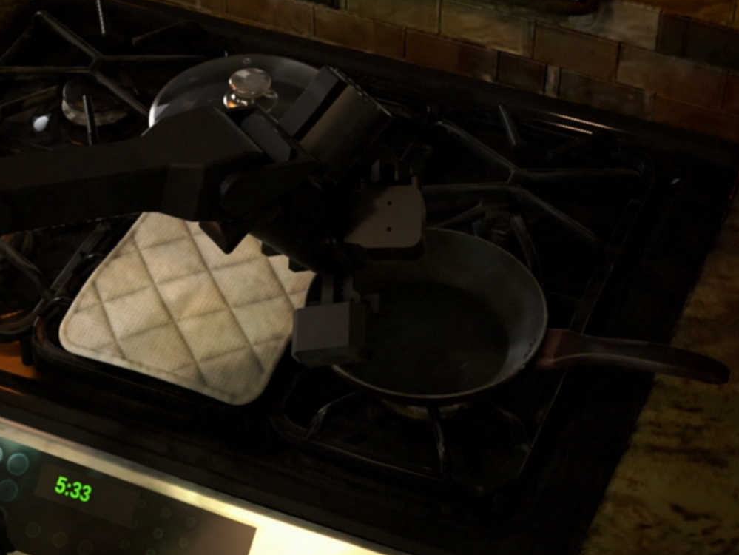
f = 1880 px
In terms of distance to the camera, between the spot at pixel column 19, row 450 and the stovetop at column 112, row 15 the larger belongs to the stovetop at column 112, row 15.
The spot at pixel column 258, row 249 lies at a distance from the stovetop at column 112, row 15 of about 0.4 metres.
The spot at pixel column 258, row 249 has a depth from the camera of 1.6 metres.
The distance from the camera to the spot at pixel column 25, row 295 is 1.7 metres.
